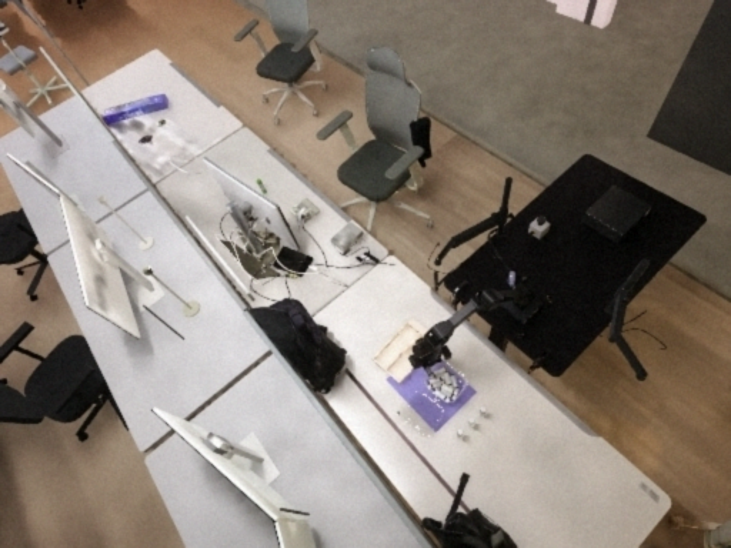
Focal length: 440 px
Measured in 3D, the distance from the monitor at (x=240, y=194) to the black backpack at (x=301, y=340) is 1.01 m.
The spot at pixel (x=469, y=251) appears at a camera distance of 3.17 m.
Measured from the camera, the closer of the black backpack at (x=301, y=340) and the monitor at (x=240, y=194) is the black backpack.
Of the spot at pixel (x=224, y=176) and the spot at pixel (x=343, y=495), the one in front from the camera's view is the spot at pixel (x=343, y=495).
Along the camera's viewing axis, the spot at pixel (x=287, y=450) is 1.95 m out.
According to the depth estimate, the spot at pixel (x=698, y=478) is 2.25 m from the camera.
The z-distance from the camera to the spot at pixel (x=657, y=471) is 2.29 m.
